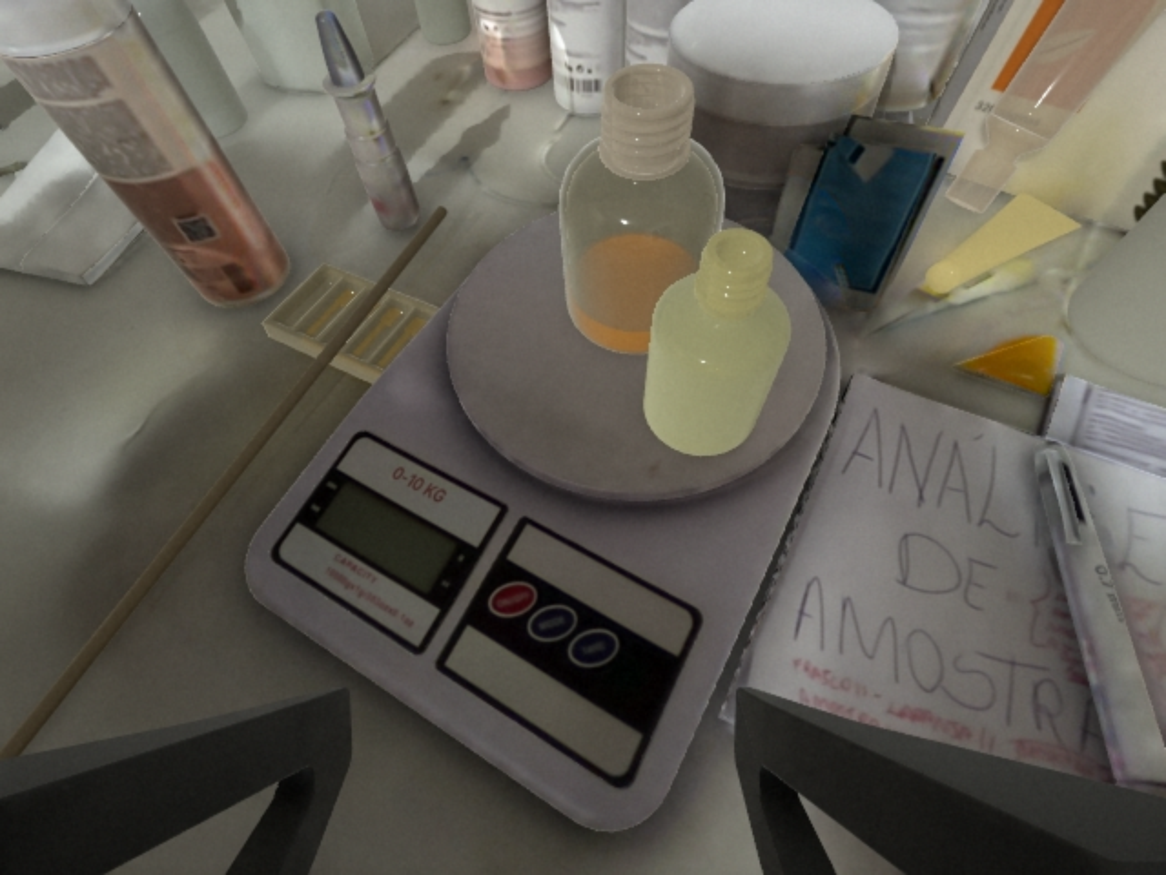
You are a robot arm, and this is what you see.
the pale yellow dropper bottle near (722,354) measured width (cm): 4
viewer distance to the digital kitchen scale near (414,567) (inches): 8
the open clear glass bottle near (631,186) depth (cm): 17
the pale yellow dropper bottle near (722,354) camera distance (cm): 16
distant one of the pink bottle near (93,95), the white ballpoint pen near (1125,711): pink bottle
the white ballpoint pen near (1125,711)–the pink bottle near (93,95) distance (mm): 389
